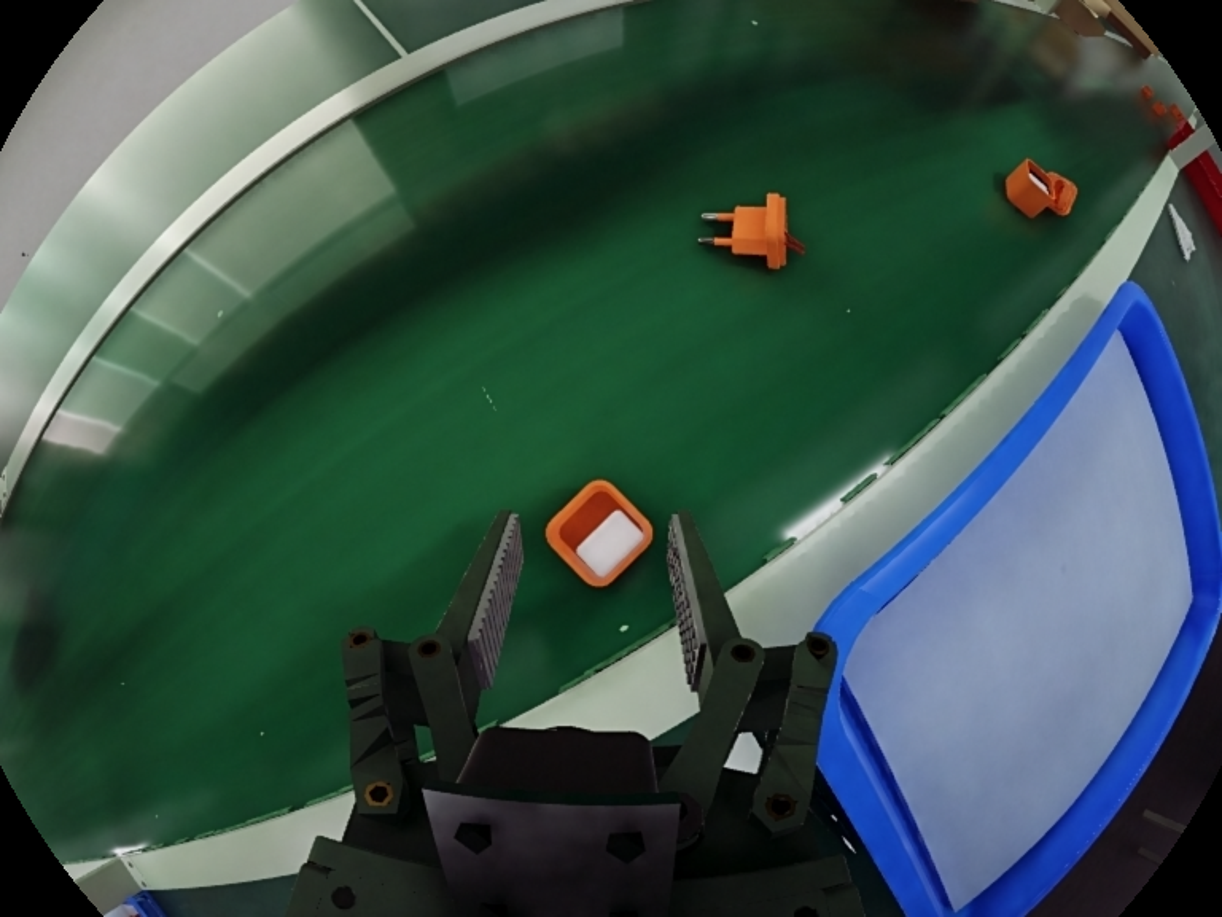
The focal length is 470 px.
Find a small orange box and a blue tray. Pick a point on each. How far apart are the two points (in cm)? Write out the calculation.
Small orange box: pixel (600, 546), depth ≈ 17.9 cm
Blue tray: pixel (885, 811), depth ≈ 14.1 cm
Gap in the image plane ≈ 17.4 cm
Depth gap = 17.9 - 14.1 = 3.8 cm
Distance = √(gap in the image plane² + depth gap²) = √(17.4² + 3.8²) = 17.8 cm
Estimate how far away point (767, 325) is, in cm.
22.5
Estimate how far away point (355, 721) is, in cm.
8.0
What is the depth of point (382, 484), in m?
0.214
